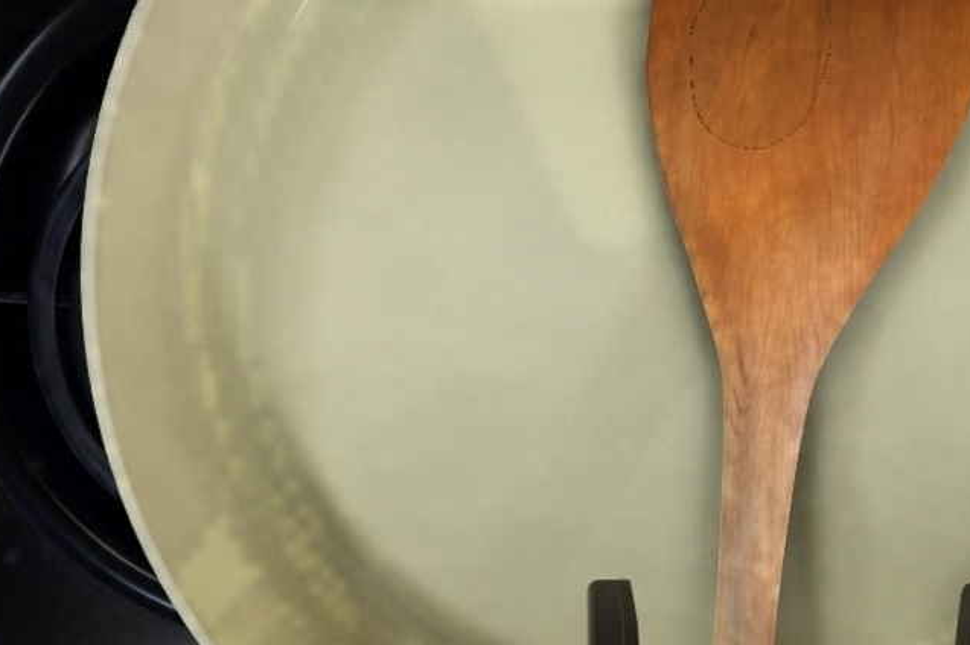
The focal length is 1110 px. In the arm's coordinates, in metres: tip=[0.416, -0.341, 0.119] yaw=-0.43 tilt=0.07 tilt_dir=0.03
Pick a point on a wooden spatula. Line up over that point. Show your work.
Wooden spatula: at (922, 69)
Spot straight below the gripper: (671, 435)
Gap right in the image: about 0.056 m
Gap up in the image: about 0.091 m
Image right, in the arm's axes = (cos(yaw), sin(yaw)) = (cos(-0.43), sin(-0.43)) = (0.909, -0.417)
Image up, in the arm's axes = (-sin(yaw), cos(yaw)) = (0.417, 0.909)
Move = gap right * image right + gap up * image up = 0.056 * (0.909, -0.417) + 0.091 * (0.417, 0.909) = (0.089, 0.059) m
Goal = tip + move = (0.416, -0.341) + (0.089, 0.059) = (0.505, -0.282) m
Distance to move = sqrt(0.089^2 + 0.059^2) = 0.107 m
Lined up before moving (within 0.02 m)? 0.107 >= 0.02, so no
